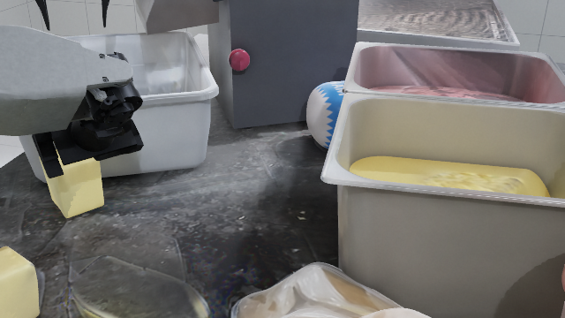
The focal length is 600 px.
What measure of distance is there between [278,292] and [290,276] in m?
0.028

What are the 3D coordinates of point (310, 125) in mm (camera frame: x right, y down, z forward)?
(53, -63, 1138)

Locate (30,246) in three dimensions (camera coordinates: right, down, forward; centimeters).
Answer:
(-36.3, 12.5, 86.0)

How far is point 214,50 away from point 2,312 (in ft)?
2.497

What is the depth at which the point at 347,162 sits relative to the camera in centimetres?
79.4

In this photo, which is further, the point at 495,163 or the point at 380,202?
the point at 495,163

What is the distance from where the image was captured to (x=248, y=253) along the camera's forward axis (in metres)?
0.850

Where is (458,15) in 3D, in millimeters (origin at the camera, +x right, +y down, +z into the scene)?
(609, -496, 2067)

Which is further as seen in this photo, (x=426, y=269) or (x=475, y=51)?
(x=475, y=51)

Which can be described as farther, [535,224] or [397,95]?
[397,95]

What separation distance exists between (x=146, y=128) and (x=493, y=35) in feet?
4.163

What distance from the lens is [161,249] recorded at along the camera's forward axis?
85.6 cm

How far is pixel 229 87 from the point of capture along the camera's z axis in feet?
3.934

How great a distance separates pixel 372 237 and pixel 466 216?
101 millimetres

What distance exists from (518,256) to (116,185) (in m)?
0.662

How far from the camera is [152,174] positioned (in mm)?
1059

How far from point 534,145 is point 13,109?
65.4 cm

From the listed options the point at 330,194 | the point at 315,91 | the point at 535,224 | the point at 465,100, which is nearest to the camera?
the point at 535,224

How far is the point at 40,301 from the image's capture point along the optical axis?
0.752 metres

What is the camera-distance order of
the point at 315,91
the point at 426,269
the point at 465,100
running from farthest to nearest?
1. the point at 315,91
2. the point at 465,100
3. the point at 426,269

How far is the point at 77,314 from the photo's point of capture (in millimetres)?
733

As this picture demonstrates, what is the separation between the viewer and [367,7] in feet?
6.974

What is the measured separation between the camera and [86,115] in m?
0.718
